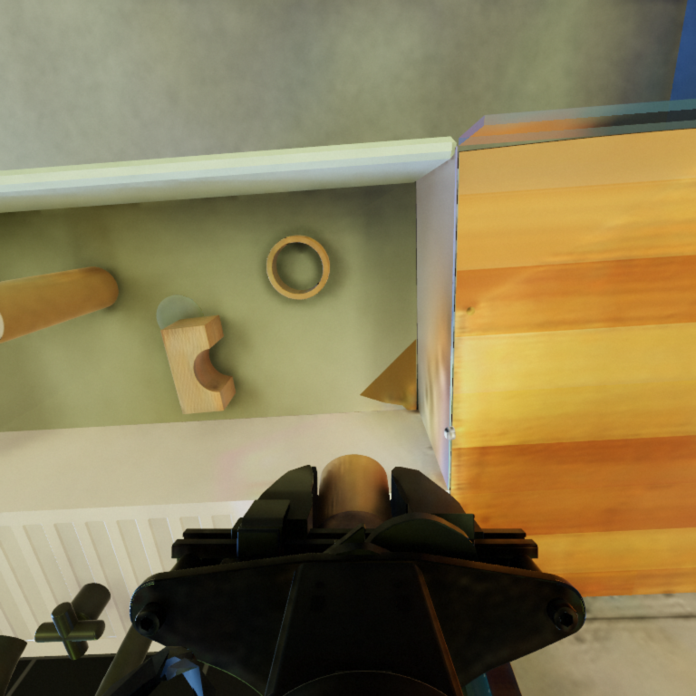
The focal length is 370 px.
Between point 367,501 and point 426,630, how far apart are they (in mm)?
68

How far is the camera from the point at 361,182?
21.4cm

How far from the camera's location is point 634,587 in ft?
0.72

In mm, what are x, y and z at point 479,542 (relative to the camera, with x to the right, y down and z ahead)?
(36, 54, 102)

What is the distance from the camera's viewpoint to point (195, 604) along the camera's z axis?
0.271 feet

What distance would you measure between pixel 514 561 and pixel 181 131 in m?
0.74

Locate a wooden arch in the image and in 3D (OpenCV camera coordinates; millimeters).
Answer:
(188, 336), at (-103, -7, 237)

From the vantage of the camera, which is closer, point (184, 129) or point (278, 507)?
point (278, 507)

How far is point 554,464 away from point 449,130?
1.986ft

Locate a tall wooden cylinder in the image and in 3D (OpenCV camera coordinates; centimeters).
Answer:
(62,301), at (-15.9, -2.6, 20.6)

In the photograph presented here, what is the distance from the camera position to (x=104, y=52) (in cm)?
58.5

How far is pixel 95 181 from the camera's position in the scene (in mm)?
152

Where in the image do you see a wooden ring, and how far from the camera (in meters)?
[275, 250], 0.232 meters

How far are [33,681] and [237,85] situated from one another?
0.73 metres

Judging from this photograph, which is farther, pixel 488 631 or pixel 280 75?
pixel 280 75

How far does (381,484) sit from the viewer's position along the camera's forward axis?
0.14 meters

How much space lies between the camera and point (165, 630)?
0.271ft

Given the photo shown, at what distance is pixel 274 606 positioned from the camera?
83 mm

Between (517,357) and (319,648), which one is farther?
(517,357)

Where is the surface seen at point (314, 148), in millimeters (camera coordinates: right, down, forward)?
(-14, -80, 148)
